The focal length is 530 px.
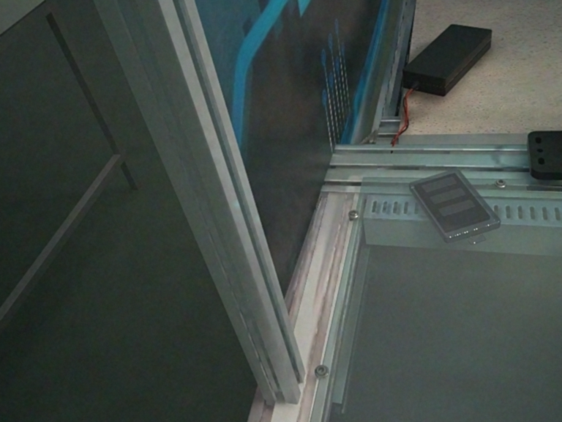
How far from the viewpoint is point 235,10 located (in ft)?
1.194

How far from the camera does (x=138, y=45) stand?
0.231m

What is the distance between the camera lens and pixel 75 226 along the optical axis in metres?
1.636

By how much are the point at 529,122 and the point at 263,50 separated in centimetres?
37.7

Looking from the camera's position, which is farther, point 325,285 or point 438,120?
point 438,120

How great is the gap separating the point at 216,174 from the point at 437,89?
51.2 cm

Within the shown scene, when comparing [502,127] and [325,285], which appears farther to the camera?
[502,127]

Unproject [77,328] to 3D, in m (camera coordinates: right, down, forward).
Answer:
(-0.587, 0.340, 1.532)

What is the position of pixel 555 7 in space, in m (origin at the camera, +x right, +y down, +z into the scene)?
(0.424, -0.314, 0.819)

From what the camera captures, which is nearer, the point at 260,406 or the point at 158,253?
the point at 260,406

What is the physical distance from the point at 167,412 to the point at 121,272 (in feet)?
1.731

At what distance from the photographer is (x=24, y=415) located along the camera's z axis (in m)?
1.356

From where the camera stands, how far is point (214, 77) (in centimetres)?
25.7

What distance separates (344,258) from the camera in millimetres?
532

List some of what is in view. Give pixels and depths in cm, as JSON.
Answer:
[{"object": "black rectangular box", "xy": [429, 79], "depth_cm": 69.5}, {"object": "dark grey rectangular slab", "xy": [462, 214], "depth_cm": 52.8}]

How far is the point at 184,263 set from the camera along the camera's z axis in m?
1.642

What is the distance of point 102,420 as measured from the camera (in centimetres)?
130.2

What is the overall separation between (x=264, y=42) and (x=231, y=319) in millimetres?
215
